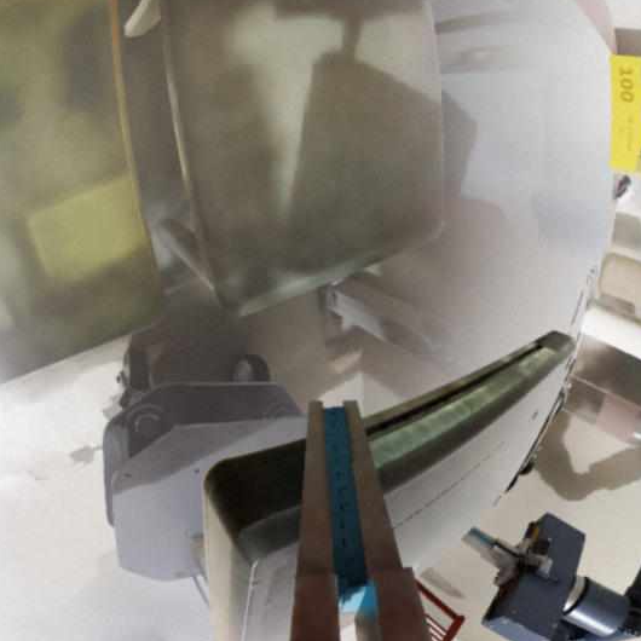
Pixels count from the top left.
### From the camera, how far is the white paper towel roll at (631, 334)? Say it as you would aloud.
Three hundred twenty-seven millimetres

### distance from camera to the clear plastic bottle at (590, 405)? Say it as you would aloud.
Four hundred eighty-four millimetres

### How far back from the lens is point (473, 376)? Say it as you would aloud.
One hundred sixty-nine millimetres

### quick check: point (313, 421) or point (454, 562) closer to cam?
Point (313, 421)

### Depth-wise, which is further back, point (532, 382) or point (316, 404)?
Point (532, 382)

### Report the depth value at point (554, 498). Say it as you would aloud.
Seven hundred ninety-two millimetres

